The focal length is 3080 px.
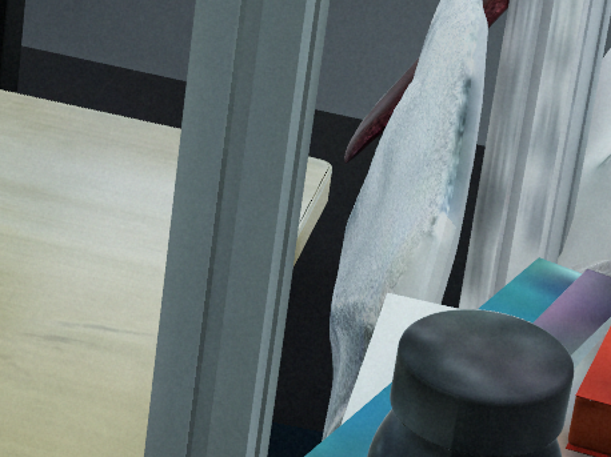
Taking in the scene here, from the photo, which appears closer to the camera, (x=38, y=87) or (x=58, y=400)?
(x=58, y=400)

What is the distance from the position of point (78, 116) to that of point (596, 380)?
0.491 metres

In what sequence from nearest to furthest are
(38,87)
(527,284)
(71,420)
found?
(71,420) → (527,284) → (38,87)

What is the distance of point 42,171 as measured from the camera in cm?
164.8

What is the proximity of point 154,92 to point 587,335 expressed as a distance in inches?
77.76

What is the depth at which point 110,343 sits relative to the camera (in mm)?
1503

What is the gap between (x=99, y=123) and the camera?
5.591 feet

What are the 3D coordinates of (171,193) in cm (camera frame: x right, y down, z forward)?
(-7.1, -1.8, 164.3)

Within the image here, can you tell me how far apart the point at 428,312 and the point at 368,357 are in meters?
0.063

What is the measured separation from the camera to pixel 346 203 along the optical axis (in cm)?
325.1

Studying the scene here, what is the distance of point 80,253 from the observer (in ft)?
5.168

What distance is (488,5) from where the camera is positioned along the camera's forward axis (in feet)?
5.995

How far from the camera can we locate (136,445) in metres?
1.426

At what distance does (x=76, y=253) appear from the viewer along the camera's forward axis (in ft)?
5.167

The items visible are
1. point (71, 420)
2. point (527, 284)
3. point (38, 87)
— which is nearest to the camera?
point (71, 420)

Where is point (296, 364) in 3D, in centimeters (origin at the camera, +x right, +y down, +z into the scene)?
(-0.8, 13.0, 295.5)

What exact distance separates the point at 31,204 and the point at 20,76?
5.971 feet

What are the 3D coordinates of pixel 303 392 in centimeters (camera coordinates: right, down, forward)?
(-0.2, 15.5, 291.2)

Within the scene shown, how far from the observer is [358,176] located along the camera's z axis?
3.306m

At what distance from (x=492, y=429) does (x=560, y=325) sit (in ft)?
1.067

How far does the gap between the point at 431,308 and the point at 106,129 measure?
0.205m
